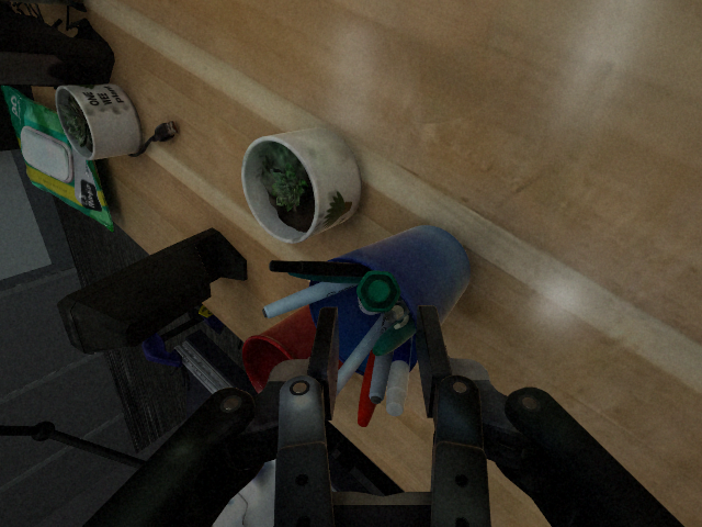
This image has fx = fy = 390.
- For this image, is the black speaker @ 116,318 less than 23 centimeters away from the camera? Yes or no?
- No
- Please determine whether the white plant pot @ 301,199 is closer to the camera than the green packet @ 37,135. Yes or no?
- Yes
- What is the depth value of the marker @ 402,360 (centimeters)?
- 21.1 centimeters
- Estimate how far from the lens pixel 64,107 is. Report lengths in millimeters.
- 452 millimeters
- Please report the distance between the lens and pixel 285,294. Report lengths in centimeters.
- 43.0 centimeters
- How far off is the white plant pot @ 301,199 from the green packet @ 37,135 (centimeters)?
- 53.7 centimeters
